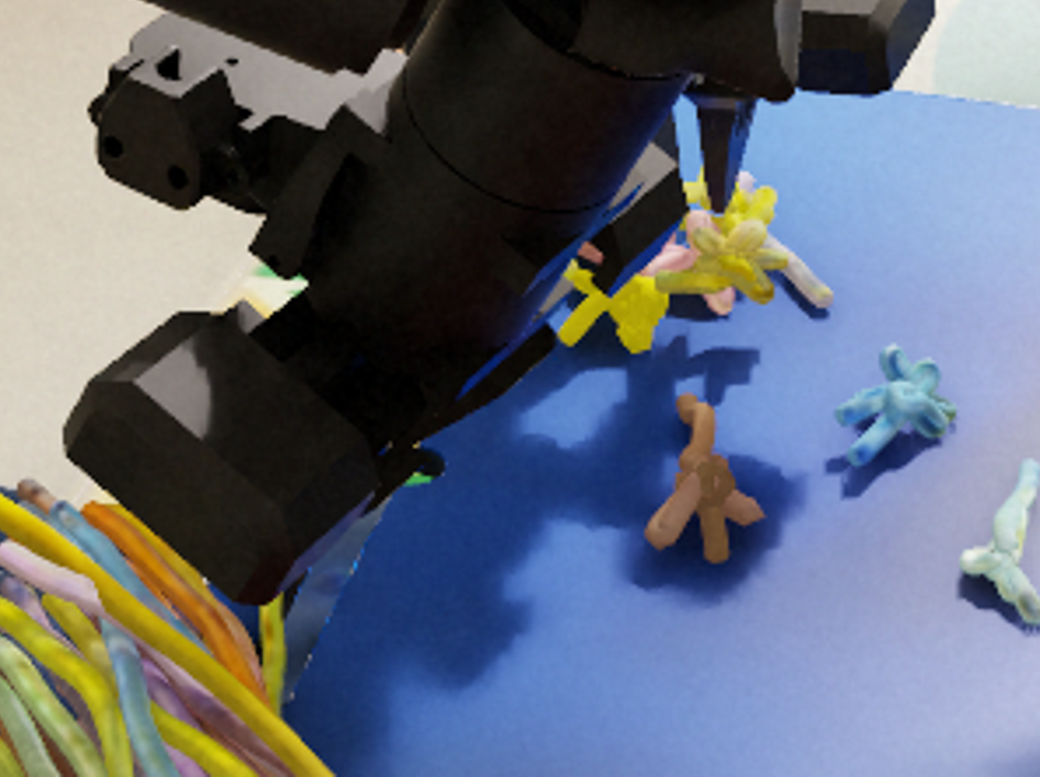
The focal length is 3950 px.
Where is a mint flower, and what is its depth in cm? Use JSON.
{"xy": [971, 561], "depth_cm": 130.2}
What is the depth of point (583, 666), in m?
1.256
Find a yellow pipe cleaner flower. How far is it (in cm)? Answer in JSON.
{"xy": [639, 295], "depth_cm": 141.3}
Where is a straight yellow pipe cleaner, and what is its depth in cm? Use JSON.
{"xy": [274, 729], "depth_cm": 113.6}
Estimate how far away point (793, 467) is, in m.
1.359
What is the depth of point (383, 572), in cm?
129.4
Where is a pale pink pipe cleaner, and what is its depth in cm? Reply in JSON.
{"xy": [57, 582], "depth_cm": 119.5}
